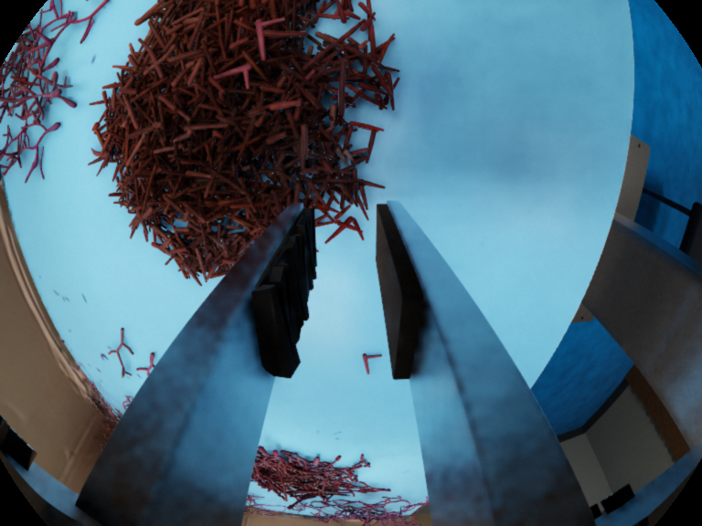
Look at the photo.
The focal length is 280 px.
am i right that point (266, 434) is further from camera than point (303, 73)
Options: Yes | No
Yes
Is point (449, 128) located more distant from the camera compared to point (239, 426)?
Options: Yes | No
Yes
How far is point (201, 261) away from point (303, 73)?
Options: 2.1 inches | 1.1 inches | 7.5 inches | 4.0 inches
4.0 inches
Tell me how far into the scene point (327, 236) sits, measured from the camera.
Options: 11.5 inches | 5.2 inches | 25.2 inches | 2.4 inches
5.2 inches
Give the depth of point (201, 261) relative to the camera.
Options: 15.2 inches | 5.0 inches | 2.9 inches | 8.7 inches
5.0 inches
